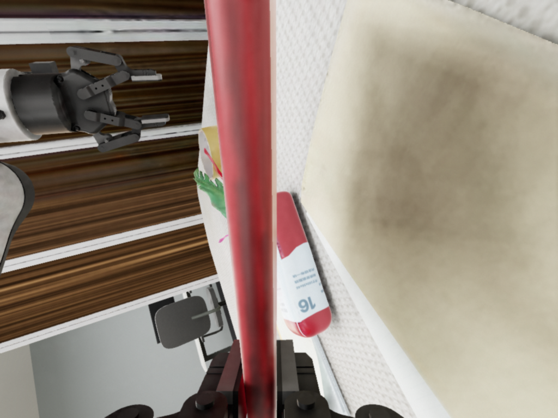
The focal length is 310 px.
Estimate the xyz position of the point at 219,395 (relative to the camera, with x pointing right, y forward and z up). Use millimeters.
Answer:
(-17, 87, -53)

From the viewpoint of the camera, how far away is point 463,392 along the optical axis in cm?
18.3

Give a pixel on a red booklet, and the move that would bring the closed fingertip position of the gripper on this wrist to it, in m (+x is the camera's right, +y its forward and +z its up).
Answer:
(247, 133), offset (0.001, -0.067, 0.077)

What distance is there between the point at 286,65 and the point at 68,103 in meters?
0.299

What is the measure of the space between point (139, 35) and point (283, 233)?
537mm

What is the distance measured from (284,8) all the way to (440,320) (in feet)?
0.937

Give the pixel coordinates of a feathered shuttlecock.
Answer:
(211,191)

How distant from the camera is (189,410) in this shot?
81mm

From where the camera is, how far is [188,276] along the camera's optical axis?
1.646 metres

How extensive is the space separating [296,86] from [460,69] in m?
0.176

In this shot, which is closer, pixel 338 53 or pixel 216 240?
pixel 338 53

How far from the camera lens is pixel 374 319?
0.250 m

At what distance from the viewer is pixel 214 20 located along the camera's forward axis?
4.5 cm

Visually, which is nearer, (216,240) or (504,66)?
(504,66)

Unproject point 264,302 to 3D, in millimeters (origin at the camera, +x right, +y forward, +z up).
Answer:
(-4, 76, -23)

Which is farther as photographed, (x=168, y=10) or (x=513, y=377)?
(x=168, y=10)

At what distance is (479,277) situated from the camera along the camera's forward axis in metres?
0.156

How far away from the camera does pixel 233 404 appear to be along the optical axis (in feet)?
0.298

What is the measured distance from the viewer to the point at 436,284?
0.183 meters
